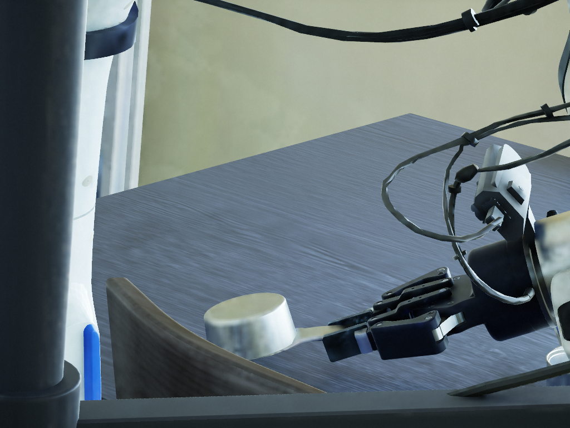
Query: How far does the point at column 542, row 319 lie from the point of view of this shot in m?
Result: 1.73 metres
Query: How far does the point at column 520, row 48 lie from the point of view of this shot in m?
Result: 3.07 metres
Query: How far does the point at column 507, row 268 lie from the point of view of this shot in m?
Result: 1.73 metres
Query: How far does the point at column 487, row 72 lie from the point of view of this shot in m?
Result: 3.11 metres
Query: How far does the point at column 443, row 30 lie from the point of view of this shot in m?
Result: 1.29 metres
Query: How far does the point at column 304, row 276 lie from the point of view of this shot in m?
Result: 2.02 metres
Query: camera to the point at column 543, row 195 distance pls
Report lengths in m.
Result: 2.33 metres
